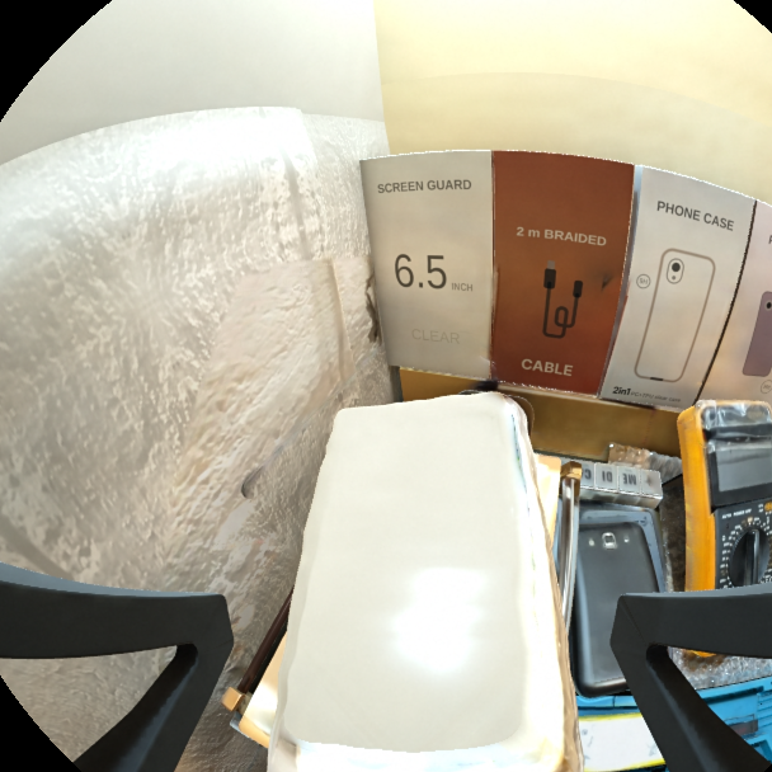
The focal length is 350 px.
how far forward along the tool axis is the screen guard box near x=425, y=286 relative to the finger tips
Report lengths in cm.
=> Approx. 19.0 cm.
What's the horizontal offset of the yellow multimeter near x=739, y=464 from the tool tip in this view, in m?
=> Right 0.218 m.
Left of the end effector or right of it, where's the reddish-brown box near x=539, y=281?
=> Right.
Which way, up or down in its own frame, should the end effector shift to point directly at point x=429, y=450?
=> Up.
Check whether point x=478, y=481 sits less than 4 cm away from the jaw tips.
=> Nope.
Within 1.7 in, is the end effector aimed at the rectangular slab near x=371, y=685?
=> Yep.
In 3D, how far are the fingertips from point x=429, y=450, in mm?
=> Approx. 84 mm.
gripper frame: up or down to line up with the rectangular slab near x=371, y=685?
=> Down.
